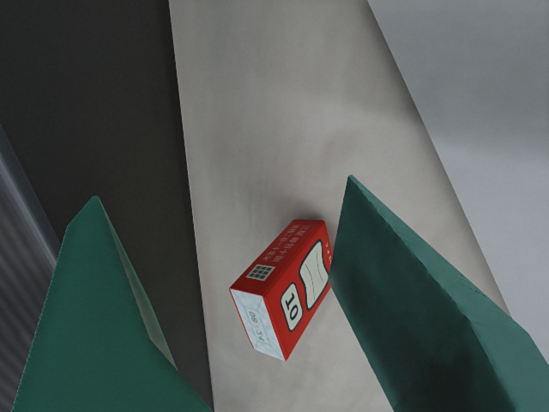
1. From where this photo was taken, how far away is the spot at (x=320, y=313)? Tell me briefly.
26.0 cm from the camera.
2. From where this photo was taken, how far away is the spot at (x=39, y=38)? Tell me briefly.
13.8 cm from the camera.
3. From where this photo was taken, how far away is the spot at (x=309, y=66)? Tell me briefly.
15.9 cm from the camera.
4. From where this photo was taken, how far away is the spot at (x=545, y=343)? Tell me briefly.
15.5 cm from the camera.
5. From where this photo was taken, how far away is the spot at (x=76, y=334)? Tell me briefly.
3.9 cm from the camera.
